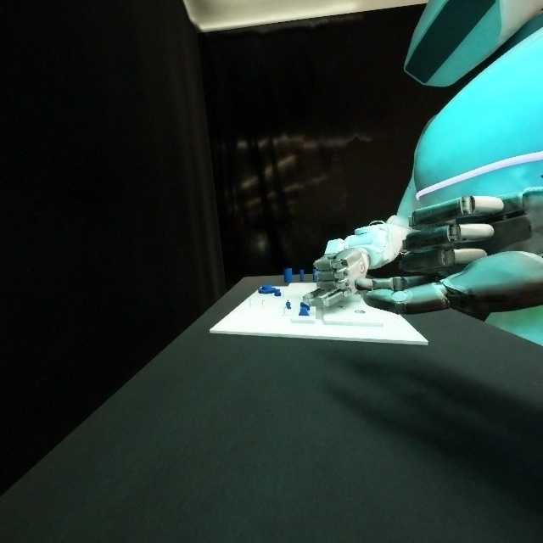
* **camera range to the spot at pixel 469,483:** 0.142 m
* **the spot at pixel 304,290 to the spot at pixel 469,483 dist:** 0.491 m
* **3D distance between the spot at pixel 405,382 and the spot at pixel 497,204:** 0.205 m
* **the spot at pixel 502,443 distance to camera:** 0.167 m
